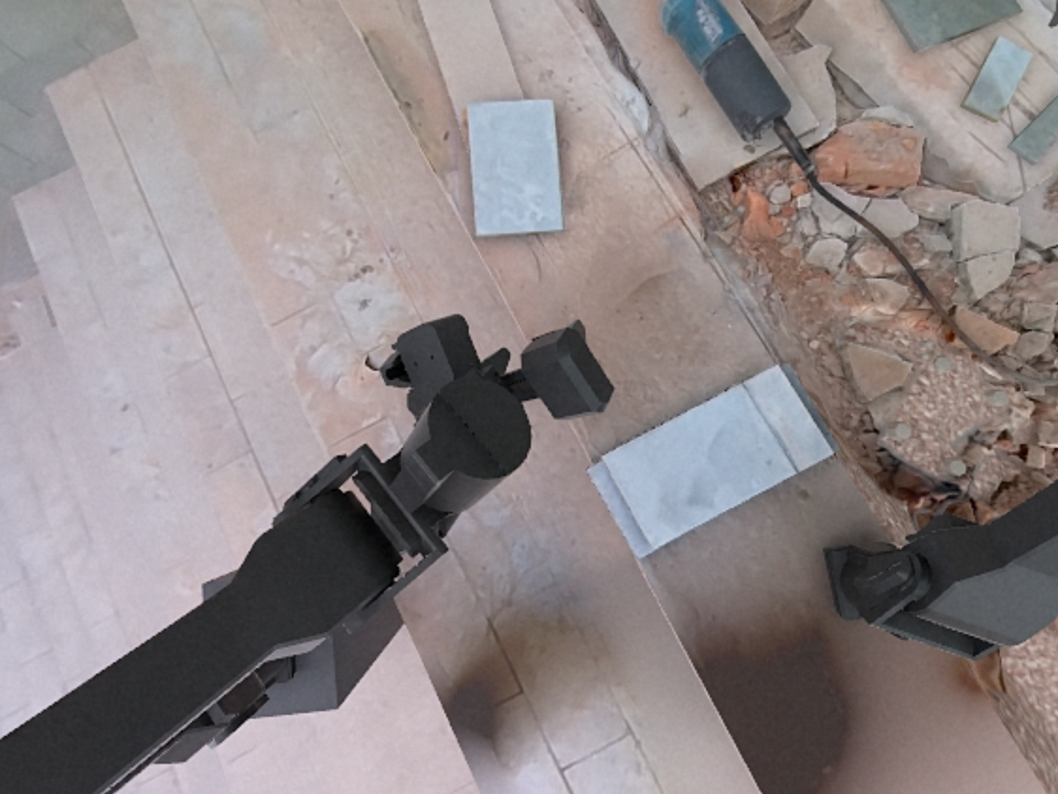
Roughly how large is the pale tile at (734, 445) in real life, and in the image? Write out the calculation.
True span ~ 19.8 cm
Edges: (627, 502), (805, 408)
Span in the image = sqrt((805 - 627)**2 + (502 - 408)**2) = 201 px
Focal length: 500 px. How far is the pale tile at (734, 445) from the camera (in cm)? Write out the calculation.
Depth = focal length * true span / span in the image = 500 * 19.8 / 201 = 49.3 cm
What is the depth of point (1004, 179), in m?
0.56
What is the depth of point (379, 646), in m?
0.65
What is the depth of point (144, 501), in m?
1.10
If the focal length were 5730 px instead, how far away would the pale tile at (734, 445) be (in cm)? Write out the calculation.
Depth = focal length * true span / span in the image = 5730 * 19.8 / 201 = 564.4 cm
